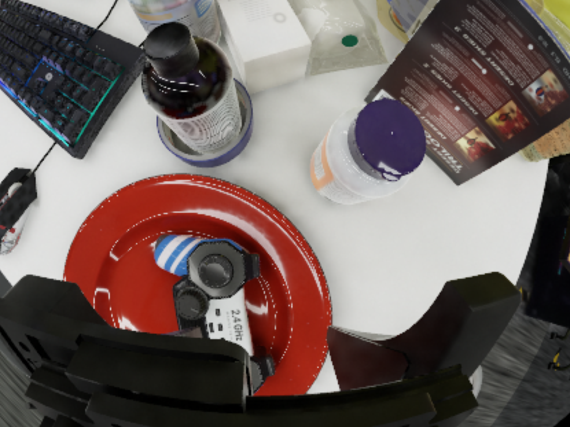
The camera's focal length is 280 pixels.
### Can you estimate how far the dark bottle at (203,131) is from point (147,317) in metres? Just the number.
0.182

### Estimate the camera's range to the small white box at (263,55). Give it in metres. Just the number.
0.194

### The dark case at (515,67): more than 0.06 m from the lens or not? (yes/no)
yes

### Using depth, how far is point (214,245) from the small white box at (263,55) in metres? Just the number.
0.152

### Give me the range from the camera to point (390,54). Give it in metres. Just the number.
0.265

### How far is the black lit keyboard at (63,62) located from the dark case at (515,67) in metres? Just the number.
0.430

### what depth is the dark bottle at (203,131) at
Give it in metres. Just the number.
0.182

